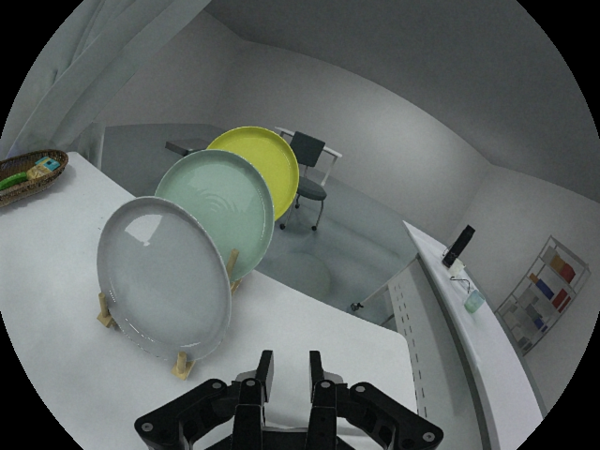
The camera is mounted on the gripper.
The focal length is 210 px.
What's the distance from my viewpoint to the brown wicker basket at <66, 157>? I need it in cm. about 31.2 centimetres
What's the distance from my viewpoint to the chair at <317, 191>? I need it in cm. about 201.2 centimetres
What's the distance from my viewpoint to the wooden plate rack at <179, 367>? I need it in cm. about 16.8 centimetres
